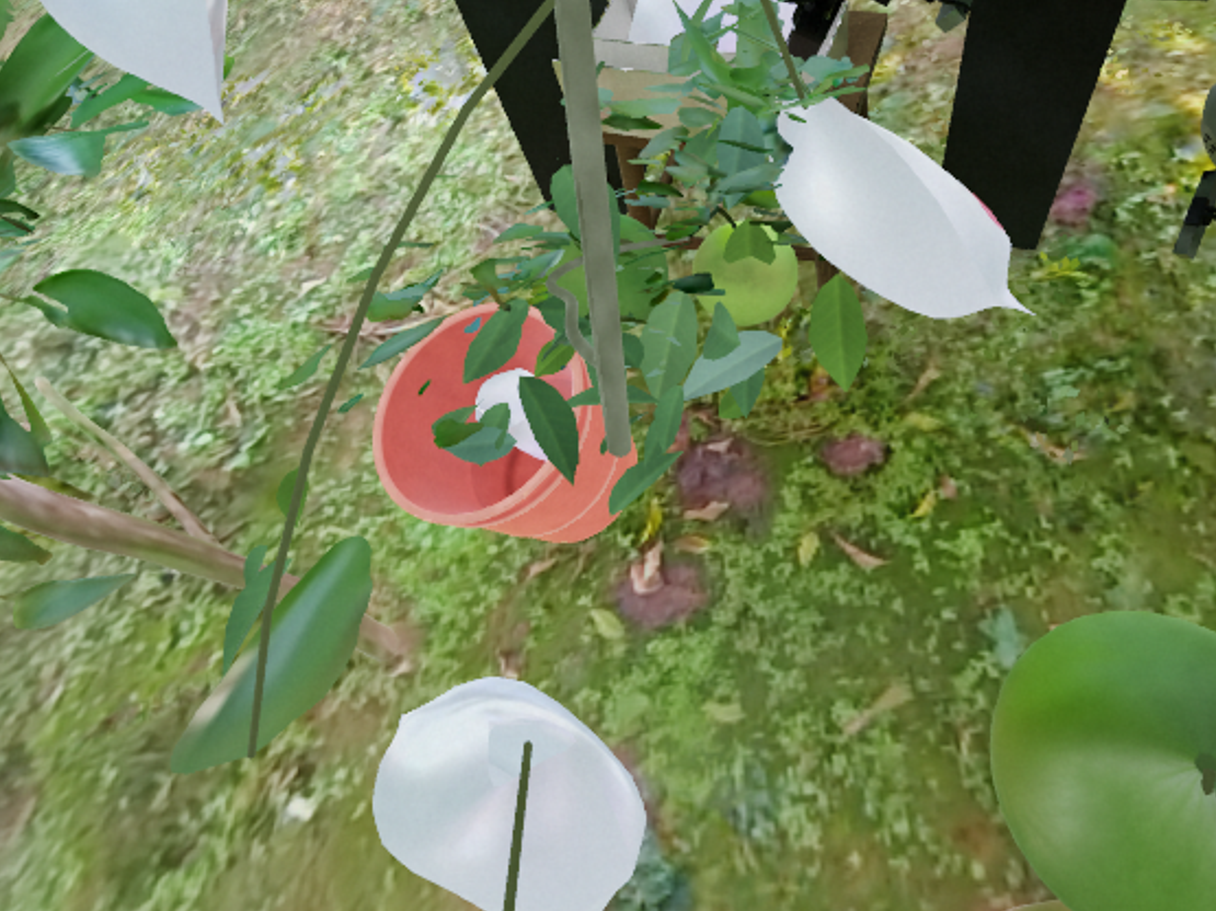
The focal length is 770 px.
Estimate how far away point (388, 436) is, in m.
0.948
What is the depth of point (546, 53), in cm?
98.9
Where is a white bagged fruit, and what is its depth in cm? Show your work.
Pixel: (829, 193)
Opposite edges: (856, 279), (937, 166)
Apparent size = √((937 − 856)² + (279 − 166)²) = 139 px
Physical size ≈ 6.2 cm
Depth = focal length × physical size / apparent size = 770 × 6.2 / 139 = 34.3 cm
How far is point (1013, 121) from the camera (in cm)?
86.0
